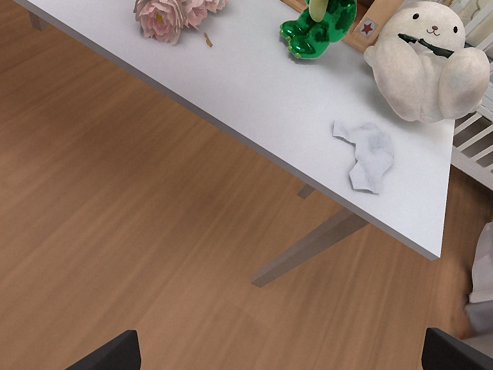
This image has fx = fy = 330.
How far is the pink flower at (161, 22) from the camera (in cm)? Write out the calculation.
True size ≈ 7.1 cm
Endpoints: (139, 22), (185, 22)
Size in the image = 185 - 139 = 46 px
Depth = focal length * true size / size in the image = 330 * 7.1 / 46 = 50.9 cm
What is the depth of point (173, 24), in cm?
51.1
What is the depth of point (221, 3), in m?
0.590
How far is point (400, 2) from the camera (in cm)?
62.8
